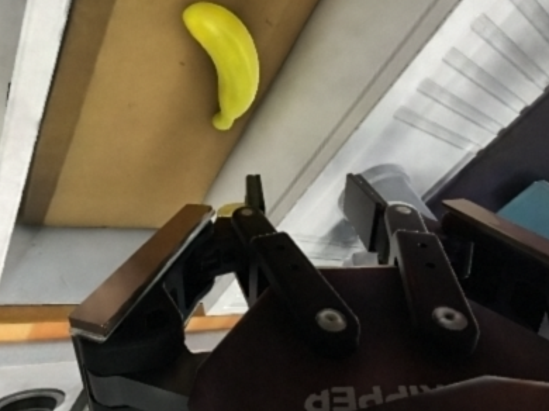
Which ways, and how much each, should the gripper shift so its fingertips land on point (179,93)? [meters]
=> 0.074 to the left, 0.034 up, 0.090 forward
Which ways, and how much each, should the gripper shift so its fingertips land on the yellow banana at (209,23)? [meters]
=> 0.048 to the left, 0.079 up, 0.055 forward
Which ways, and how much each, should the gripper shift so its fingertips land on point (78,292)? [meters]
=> 0.148 to the left, 0.100 down, 0.041 forward
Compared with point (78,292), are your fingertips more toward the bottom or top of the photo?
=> top
